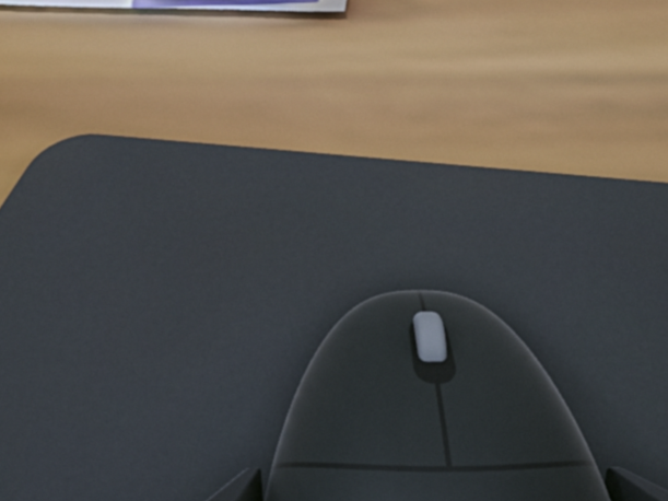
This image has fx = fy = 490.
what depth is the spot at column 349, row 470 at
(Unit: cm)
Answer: 8.7
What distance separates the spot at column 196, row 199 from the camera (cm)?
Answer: 17.6
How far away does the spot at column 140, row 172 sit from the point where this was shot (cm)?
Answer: 18.4
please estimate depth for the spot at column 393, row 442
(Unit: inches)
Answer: 3.5
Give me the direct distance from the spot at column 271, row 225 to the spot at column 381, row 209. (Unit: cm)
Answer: 3.8
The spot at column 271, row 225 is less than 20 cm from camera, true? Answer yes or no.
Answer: yes
